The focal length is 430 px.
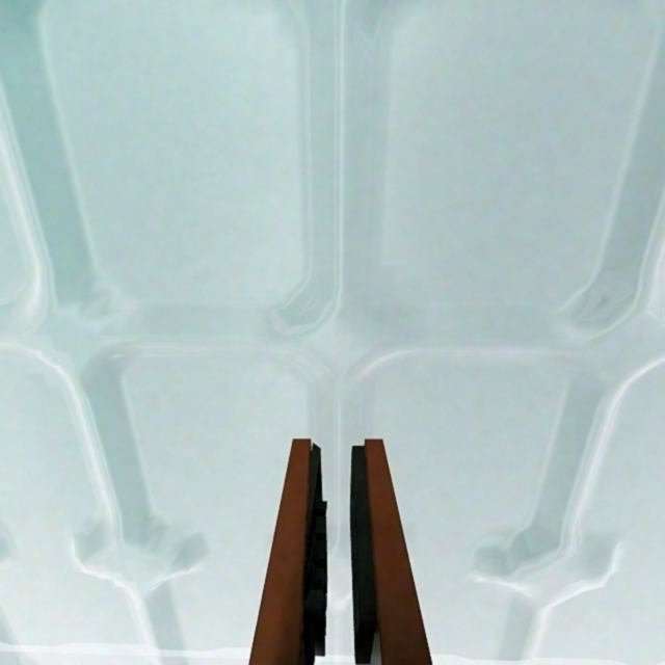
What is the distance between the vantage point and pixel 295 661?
6.6 cm

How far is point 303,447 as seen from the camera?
0.324 feet

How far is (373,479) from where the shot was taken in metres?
0.092

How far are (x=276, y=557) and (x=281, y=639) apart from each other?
0.013 metres

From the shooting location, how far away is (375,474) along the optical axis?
93 mm

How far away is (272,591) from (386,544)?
0.072 feet

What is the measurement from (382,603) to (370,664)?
0.024m

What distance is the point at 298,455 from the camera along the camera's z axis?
97mm

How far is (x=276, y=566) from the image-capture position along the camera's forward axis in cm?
7.7

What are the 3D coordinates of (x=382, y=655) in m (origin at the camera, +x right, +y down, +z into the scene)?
(0.008, 0.050, 0.067)

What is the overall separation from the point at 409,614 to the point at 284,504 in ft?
0.099

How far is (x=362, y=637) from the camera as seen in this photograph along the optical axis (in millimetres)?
78

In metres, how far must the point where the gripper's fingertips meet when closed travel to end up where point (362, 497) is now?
0.020

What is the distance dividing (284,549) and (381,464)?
0.089ft

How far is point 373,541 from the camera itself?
0.267 ft

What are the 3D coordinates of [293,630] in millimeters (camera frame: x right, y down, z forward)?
(-6, 48, 69)

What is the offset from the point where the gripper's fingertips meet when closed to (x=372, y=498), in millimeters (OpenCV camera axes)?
(7, -2, -20)

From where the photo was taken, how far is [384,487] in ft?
0.297

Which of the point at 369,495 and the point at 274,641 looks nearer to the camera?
the point at 274,641

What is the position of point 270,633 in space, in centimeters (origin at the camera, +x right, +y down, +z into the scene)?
(-1.0, 4.8, 6.9)
